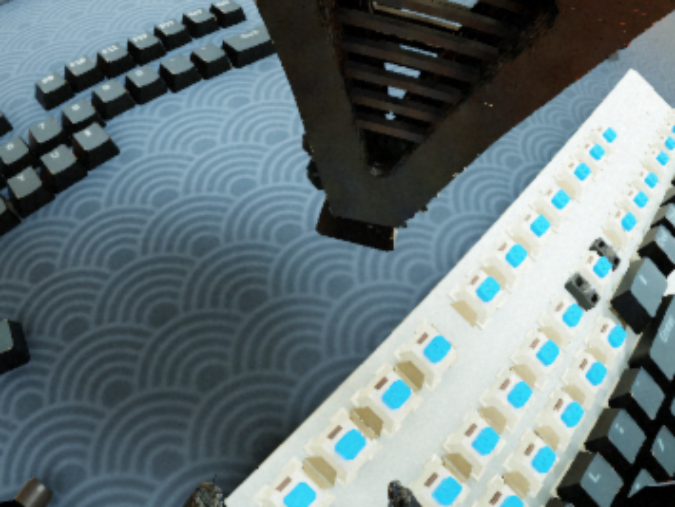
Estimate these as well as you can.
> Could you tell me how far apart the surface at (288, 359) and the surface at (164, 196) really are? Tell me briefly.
Close to 8.8 centimeters.
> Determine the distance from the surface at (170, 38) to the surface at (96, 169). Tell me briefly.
About 9.5 centimeters.
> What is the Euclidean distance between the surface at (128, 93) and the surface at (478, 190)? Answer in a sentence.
They're about 17.2 centimeters apart.
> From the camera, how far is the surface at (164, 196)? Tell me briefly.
Somewhere near 21.4 centimeters.
